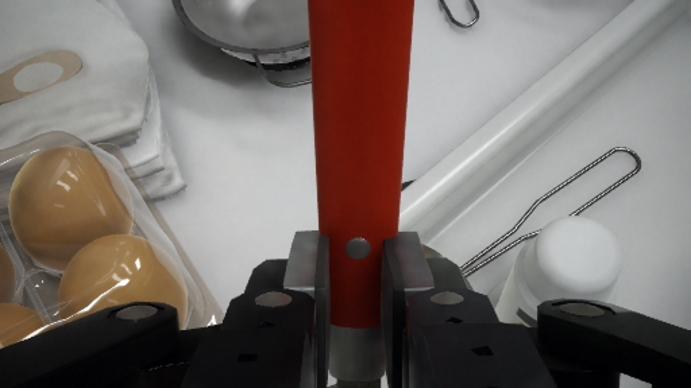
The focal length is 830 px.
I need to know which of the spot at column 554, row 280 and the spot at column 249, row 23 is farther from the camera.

The spot at column 249, row 23.

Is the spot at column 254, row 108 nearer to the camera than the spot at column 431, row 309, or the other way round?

The spot at column 431, row 309.

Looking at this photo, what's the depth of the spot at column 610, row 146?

388 millimetres.

